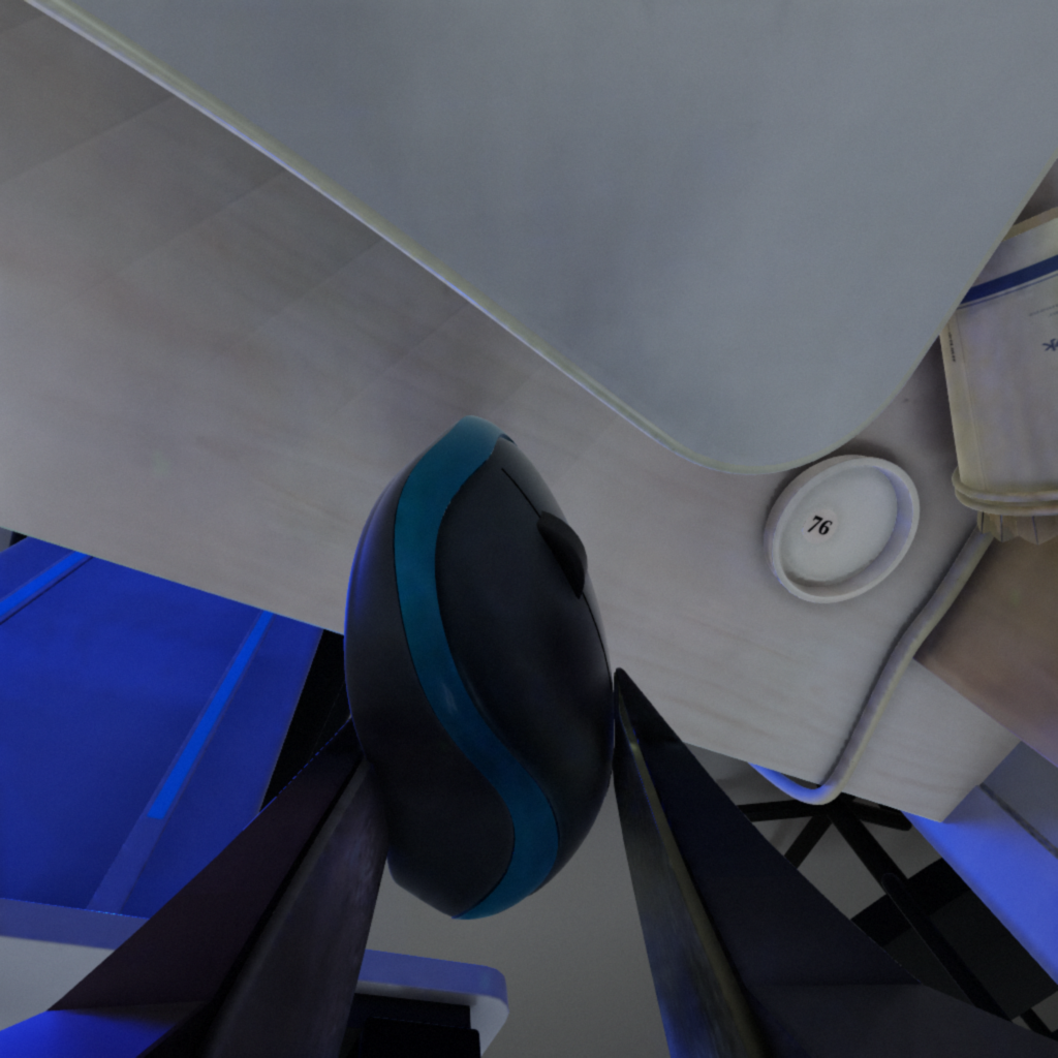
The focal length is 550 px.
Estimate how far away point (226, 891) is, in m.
0.064
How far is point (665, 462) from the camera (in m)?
0.219
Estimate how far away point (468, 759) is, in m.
0.073
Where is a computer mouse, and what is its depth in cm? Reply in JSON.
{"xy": [434, 559], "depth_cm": 6.6}
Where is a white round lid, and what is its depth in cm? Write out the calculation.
Position in the image: (818, 549)
Edge pixels: (782, 585), (900, 467)
Size in the image = sqrt((900 - 782)^2 + (585 - 467)^2) = 167 px
Physical size ≈ 6.7 cm
Distance from the camera = focal length * physical size / size in the image = 550 * 6.7 / 167 = 22.1 cm
